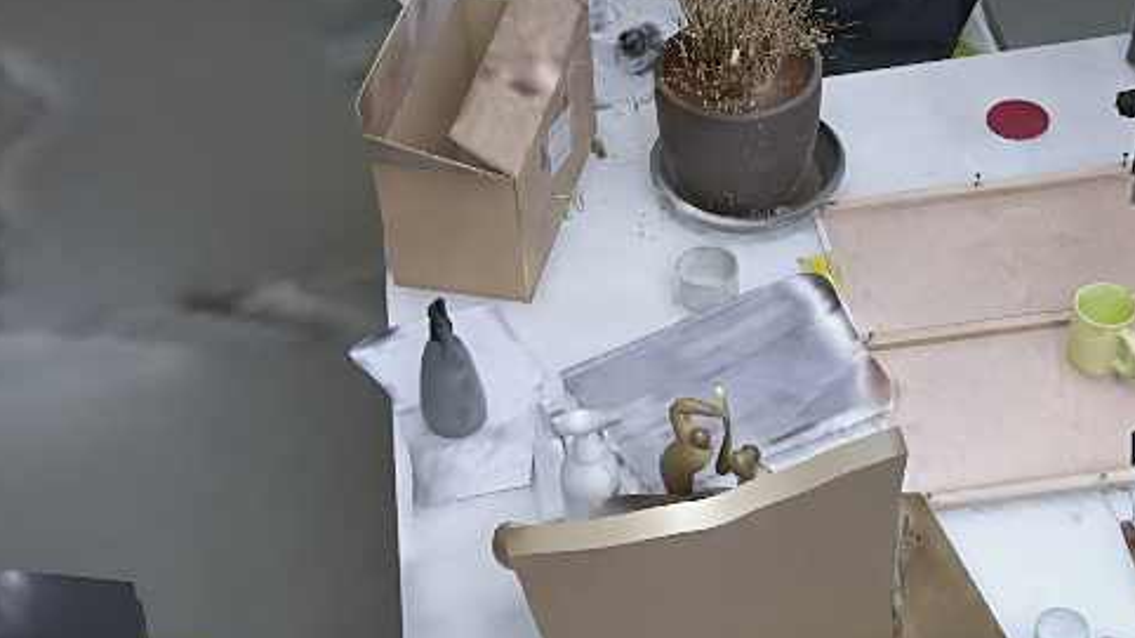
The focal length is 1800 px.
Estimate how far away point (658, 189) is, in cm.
250.6
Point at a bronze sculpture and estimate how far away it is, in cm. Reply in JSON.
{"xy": [782, 575], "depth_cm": 182.5}
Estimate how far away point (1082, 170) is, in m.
2.519
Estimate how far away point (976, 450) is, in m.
2.215
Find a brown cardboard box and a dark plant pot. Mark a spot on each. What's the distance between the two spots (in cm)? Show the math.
Brown cardboard box: at (523, 24), depth: about 239.6 cm
Dark plant pot: at (738, 144), depth: about 237.5 cm
Gap across the image: about 32.9 cm
Depth gap = 239.6 - 237.5 = 2.1 cm
Distance = sqrt(gap across the image^2 + depth gap^2) = sqrt(32.9^2 + 2.1^2) = 33.0 cm
